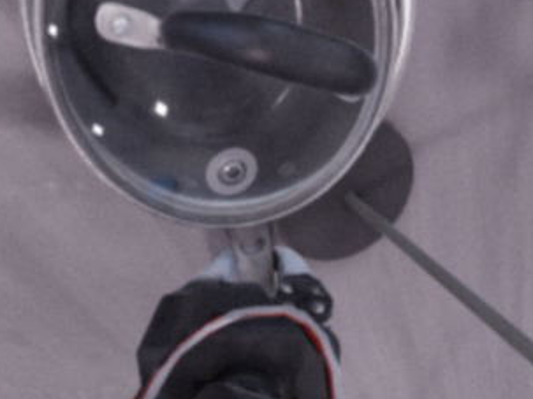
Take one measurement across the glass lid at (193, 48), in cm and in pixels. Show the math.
Physical span: about 14.3 cm
Opposite edges: (35, 48), (397, 48)
Apparent span = 397 - 35 = 362 px
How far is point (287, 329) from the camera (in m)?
0.119
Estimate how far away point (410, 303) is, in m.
0.405
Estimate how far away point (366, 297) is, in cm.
37.7
